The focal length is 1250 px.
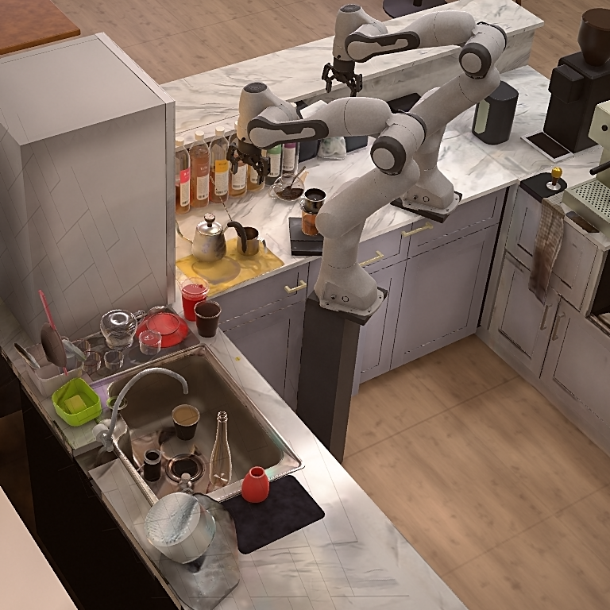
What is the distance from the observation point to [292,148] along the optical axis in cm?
438.9

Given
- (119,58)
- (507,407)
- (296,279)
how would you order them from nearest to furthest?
1. (119,58)
2. (296,279)
3. (507,407)

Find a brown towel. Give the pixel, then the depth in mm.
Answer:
(542,252), 4561 mm

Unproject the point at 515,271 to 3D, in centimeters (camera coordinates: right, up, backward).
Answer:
(80.5, 12.9, -476.6)

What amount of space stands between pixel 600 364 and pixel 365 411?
89.9 centimetres

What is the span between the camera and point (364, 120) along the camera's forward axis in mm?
3497

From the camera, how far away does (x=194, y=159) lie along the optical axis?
417.3 centimetres

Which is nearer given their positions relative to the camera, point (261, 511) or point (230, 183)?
point (261, 511)

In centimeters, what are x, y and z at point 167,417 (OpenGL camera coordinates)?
(-41.9, -34.3, -381.6)

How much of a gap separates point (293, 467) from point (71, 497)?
2.246 ft

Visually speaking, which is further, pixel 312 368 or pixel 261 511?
pixel 312 368

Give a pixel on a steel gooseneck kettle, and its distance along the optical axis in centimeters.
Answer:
(204, 249), 405.7 centimeters

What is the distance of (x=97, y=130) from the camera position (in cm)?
334.5

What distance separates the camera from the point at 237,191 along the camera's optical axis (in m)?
4.35

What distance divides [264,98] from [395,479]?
157.9 cm

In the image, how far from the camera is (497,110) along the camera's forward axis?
461.8 cm

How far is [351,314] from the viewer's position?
3.91 m

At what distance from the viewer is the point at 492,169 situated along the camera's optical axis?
4.60 meters

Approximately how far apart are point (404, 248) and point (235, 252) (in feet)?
2.17
